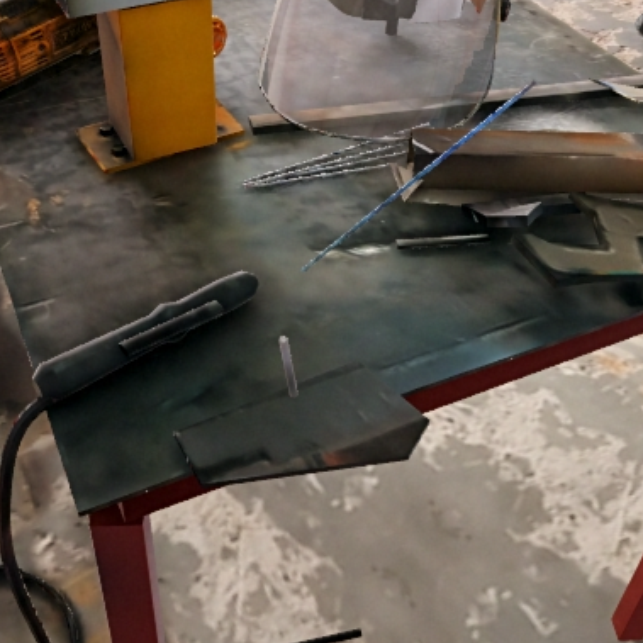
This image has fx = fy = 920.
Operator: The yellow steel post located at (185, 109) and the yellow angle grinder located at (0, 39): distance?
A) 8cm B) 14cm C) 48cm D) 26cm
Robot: D)
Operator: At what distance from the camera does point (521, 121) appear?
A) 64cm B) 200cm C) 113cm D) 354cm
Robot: C)
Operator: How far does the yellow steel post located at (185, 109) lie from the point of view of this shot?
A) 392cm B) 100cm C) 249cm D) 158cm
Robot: B)
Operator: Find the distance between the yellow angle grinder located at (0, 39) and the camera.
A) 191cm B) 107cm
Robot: B)
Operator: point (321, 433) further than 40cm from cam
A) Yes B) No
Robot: A)
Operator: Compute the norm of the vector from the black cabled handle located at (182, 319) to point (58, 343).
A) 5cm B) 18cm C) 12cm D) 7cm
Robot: C)
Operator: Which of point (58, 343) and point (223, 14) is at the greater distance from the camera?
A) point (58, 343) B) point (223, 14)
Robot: B)
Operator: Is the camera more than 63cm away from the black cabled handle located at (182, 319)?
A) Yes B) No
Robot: A)
